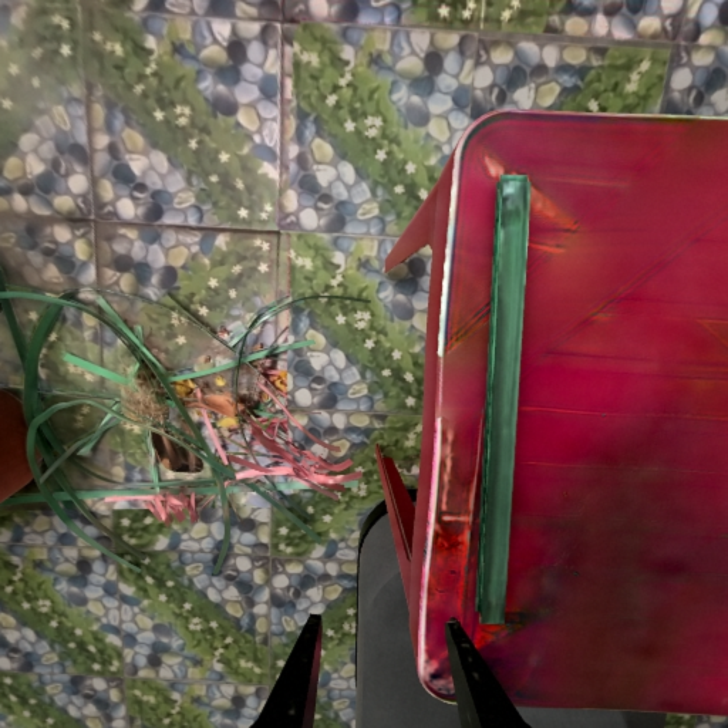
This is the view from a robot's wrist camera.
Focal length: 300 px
Estimate the distance between the camera and the spot at (24,641). [inches] Digits only.
=> 32.5
Who is nearer to the camera, the spot at (262,314) or the spot at (22,700)?
=> spot at (262,314)
Say whether the spot at (9,640) sits closer to the lens than the green strip scraps at (40,336) does. Yes or no?
=> No
Identify the one closer to the camera: the spot at (512,246) or the spot at (131,629).
=> spot at (512,246)
Tell me the distance between the camera and the spot at (152,654). [inches] Digits only.
=> 32.7
